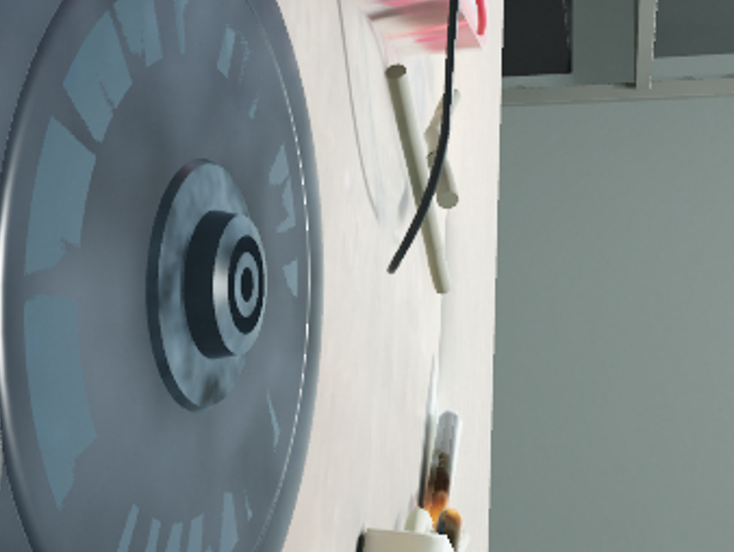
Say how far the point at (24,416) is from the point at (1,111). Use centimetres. That's roughly 3.9cm.
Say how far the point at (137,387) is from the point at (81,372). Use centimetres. That's roughly 1.6cm.
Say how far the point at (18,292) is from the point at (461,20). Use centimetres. That's roughly 28.1cm.
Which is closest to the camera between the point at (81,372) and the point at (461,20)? The point at (81,372).
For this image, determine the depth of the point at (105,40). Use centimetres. The point at (105,40) sits about 13.6cm away.
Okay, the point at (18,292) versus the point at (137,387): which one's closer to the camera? I'd say the point at (18,292).
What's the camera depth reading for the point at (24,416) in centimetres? Its depth is about 11.8cm.
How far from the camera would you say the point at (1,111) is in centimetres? Its depth is about 11.1cm.
